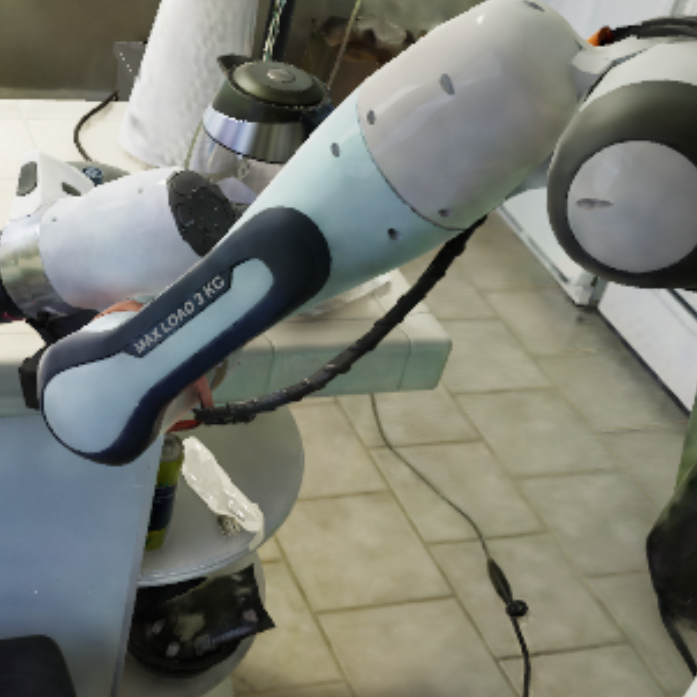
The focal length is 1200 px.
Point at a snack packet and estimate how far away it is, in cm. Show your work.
Position in the image: (169, 626)
Edge pixels: (145, 638), (260, 596)
Span in the image = sqrt((260 - 145)^2 + (638 - 596)^2) = 122 px
Physical span: about 17.3 cm
Distance from the camera = focal length * physical span / span in the image = 1200 * 17.3 / 122 = 170.2 cm
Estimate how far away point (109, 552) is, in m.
1.342
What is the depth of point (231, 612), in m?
1.599
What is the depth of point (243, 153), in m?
1.147
